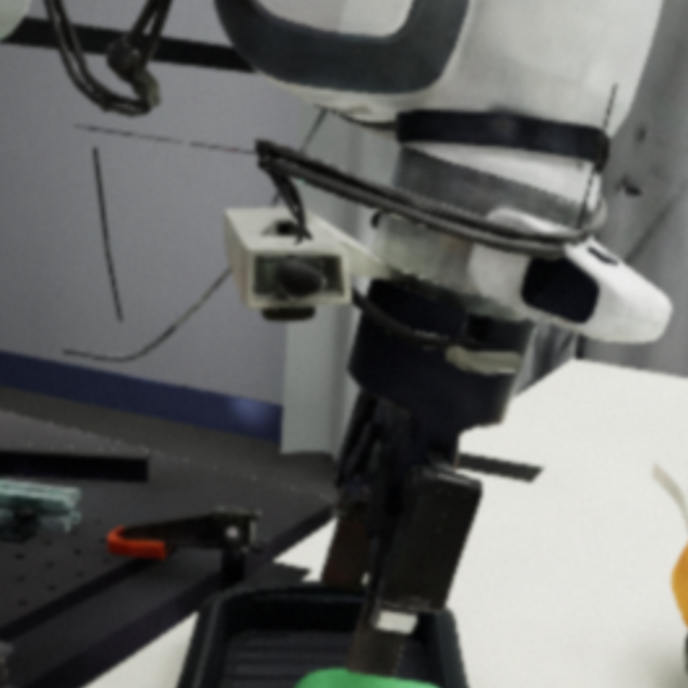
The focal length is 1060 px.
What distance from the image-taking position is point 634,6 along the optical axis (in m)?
0.409

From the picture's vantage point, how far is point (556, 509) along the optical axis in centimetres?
91.0

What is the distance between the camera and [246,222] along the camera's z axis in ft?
1.464

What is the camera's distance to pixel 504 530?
85.7 centimetres

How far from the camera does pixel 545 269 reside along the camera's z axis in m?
0.408

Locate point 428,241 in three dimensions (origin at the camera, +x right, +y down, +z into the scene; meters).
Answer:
(0.035, -0.040, 0.425)

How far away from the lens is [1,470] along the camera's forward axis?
93.0 centimetres

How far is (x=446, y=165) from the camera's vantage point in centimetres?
42.1

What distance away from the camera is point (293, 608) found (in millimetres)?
666

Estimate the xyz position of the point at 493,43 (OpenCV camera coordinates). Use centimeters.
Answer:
(5.8, -11.4, 41.1)

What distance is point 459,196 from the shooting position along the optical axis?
419 mm
